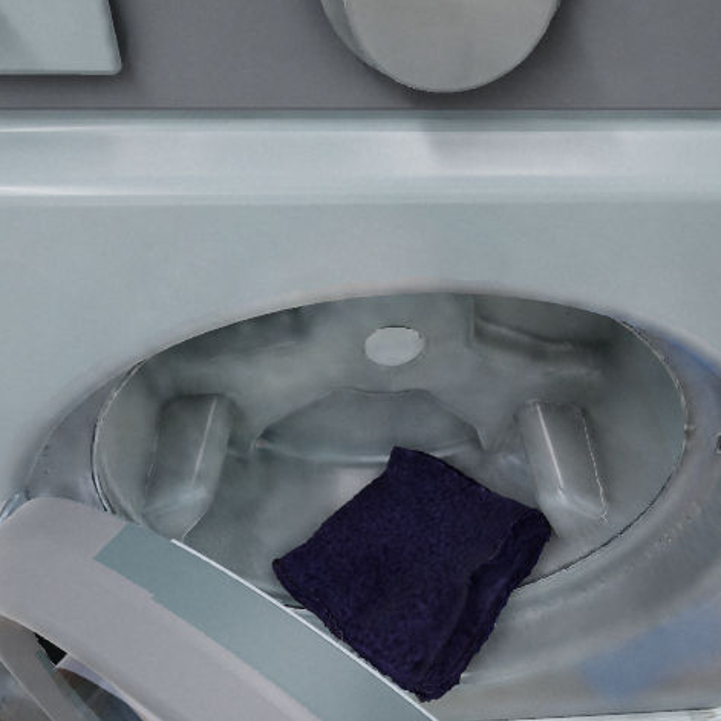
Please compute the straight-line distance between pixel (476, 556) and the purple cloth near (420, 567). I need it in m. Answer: Around 0.029 m.
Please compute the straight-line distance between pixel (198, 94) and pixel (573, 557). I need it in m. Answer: Around 0.290 m.
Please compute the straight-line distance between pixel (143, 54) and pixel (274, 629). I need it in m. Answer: Around 0.118 m.
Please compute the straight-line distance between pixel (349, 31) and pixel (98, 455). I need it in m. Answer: Around 0.209 m.
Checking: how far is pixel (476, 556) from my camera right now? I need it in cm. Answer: Around 40.3 cm.
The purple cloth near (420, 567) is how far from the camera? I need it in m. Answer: Around 0.410 m.
